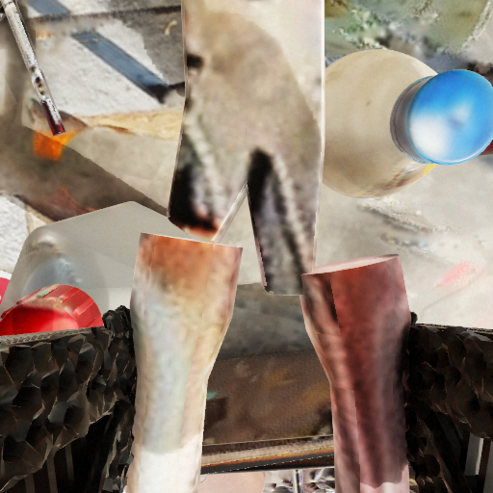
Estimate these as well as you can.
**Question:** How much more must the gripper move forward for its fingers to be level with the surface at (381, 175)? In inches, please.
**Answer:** approx. 4.4 inches

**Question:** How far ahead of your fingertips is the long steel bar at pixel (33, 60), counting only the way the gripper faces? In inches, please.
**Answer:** approx. 11.8 inches

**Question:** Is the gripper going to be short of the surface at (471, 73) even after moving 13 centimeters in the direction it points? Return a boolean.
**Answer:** false

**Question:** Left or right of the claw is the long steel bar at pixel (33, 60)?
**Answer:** left

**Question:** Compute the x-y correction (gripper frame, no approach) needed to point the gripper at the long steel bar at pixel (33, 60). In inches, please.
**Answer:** 7.0 inches left; 4.0 inches up

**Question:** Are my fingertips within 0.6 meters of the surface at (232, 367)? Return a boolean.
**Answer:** true

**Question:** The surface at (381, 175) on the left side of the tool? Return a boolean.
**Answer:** false

